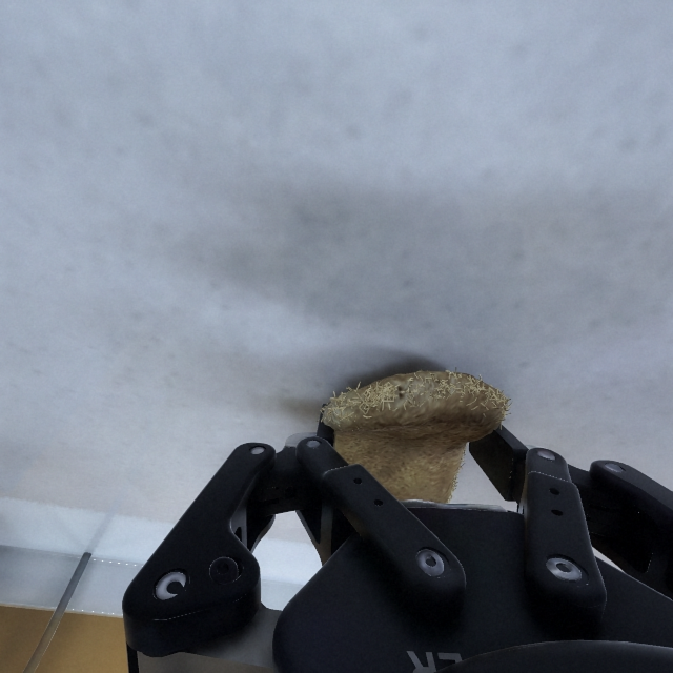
Depth estimate for the spot at pixel x=470, y=502, please. Reply in plain English. -> I'd say 23.6 cm.
How far into the scene is the spot at pixel x=357, y=150, counting from the camera? Reply in plain English. -> It's roughly 9.0 cm from the lens.
Relative to the spot at pixel x=653, y=88, how far back does the spot at pixel x=246, y=425 sit? Reply in plain English. -> The spot at pixel x=246, y=425 is farther by 10.5 cm.
Is the spot at pixel x=629, y=293 farther from the camera than the spot at pixel x=513, y=70? Answer yes or no. -> Yes
How far away does the spot at pixel x=303, y=358 sit from the point where this was shot? Reply in plain English. -> 14.5 cm from the camera.
Not the pixel distance, the real one: how far is the spot at pixel x=357, y=150 from the spot at pixel x=629, y=293? Reply in plain English. -> Close to 10.9 cm.
